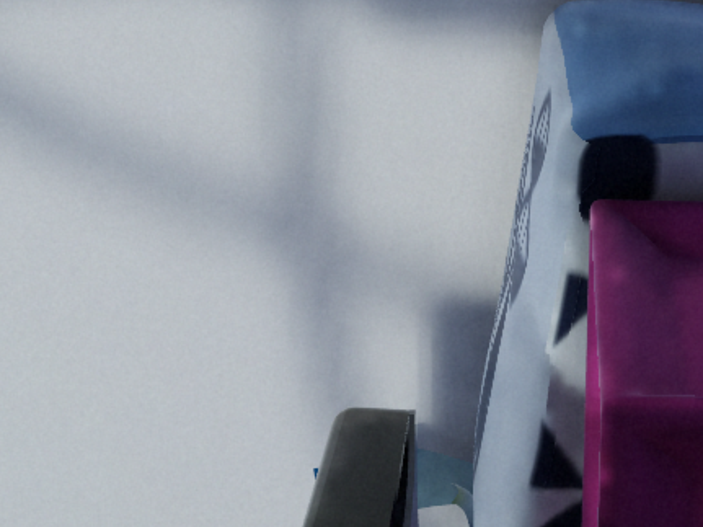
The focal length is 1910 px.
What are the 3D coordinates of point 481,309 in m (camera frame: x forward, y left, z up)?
(0.286, -0.020, -0.007)

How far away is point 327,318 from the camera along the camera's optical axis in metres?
0.29

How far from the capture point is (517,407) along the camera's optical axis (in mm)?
212

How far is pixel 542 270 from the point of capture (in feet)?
0.68

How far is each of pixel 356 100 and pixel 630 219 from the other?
91 millimetres

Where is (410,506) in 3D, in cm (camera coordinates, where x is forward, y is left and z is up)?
(14.0, -0.4, -1.8)

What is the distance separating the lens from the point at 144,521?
30.3cm

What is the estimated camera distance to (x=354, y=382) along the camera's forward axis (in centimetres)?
29.2

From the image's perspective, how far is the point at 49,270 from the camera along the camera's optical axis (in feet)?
0.95

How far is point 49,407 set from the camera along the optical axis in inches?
11.70

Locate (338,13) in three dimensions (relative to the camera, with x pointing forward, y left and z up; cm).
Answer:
(27.2, 0.2, 3.6)

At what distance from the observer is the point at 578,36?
23.7 cm

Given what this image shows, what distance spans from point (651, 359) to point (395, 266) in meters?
0.13

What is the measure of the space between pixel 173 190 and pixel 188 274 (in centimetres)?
1.3

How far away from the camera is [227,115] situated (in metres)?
0.28

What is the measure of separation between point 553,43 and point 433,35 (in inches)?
1.17
